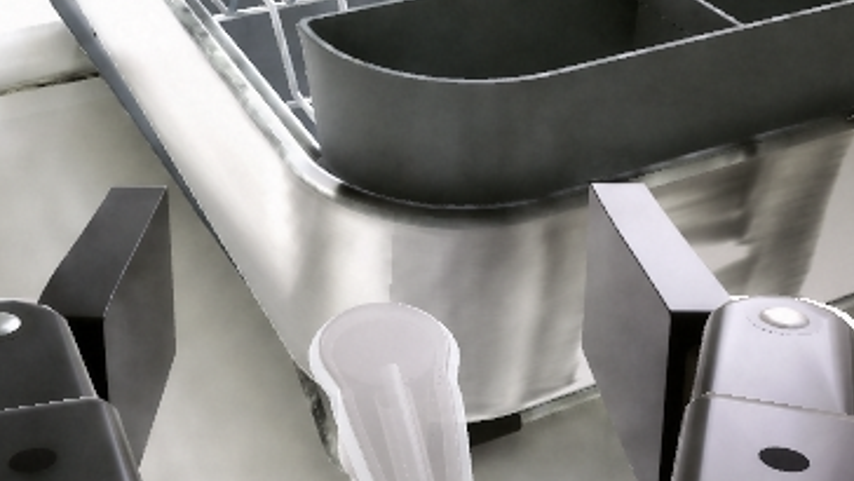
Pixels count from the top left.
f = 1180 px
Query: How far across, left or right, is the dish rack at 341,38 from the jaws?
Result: The arm's lateral step to align the jaws with the dish rack at 341,38 is 0.6 centimetres to the left.
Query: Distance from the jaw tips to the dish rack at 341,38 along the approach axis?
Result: The remaining forward travel before the fingers are even with the dish rack at 341,38 is 15.4 centimetres.
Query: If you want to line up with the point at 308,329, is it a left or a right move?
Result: With respect to the fingers, the point at 308,329 is located on the left.
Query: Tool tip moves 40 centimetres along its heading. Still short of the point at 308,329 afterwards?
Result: Nope.
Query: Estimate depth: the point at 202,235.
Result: Along the camera's viewing axis, the point at 202,235 is 47.3 centimetres out.
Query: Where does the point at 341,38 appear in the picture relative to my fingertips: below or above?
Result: In the picture, the point at 341,38 is above the fingertips.
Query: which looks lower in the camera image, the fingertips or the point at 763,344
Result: The point at 763,344 is lower in the camera image.
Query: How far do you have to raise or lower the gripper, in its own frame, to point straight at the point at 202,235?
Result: The up/down move of the end effector in its own frame that lines it up with the point at 202,235 is 11.4 centimetres down.
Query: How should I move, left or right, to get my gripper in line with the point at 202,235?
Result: In this image, the point at 202,235 sits on the gripper's left.
